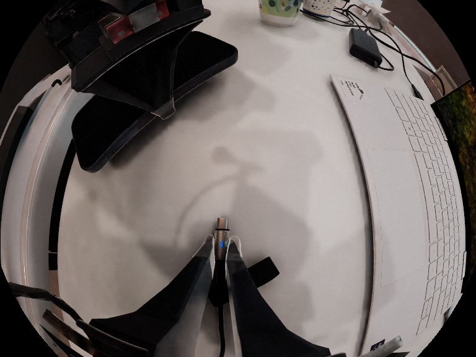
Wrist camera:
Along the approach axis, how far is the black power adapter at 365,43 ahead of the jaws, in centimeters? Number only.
15.7

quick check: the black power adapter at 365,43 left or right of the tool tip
right

